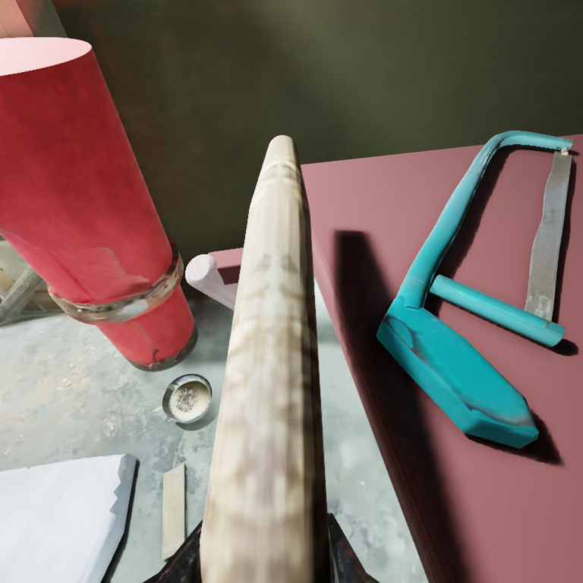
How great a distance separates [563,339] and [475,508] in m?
0.152

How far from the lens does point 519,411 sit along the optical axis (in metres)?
0.167

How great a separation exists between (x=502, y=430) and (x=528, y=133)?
1.532 feet

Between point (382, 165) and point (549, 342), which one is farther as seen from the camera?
point (382, 165)

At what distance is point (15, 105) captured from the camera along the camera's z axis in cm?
27.2

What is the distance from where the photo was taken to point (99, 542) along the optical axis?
0.443m

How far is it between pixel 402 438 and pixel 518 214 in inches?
11.84

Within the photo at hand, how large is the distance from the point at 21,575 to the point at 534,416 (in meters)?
0.654

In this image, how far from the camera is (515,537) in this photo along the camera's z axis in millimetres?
150

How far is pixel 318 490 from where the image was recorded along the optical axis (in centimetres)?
9.2

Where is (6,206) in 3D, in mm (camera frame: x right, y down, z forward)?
(-319, -95, 329)

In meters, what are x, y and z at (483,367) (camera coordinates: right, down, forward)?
(0.123, 0.048, 0.188)

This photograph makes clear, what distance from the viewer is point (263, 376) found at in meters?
0.107

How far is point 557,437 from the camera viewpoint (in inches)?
7.11

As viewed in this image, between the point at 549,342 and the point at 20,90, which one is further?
the point at 20,90

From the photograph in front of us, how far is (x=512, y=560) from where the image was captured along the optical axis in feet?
0.474

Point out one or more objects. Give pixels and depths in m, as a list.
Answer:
- teal hacksaw [484,411]: 0.167 m
- small wooden strip [171,495]: 0.512 m
- large red cylinder [55,152]: 0.311 m

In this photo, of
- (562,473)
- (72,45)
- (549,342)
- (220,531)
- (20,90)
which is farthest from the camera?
(72,45)
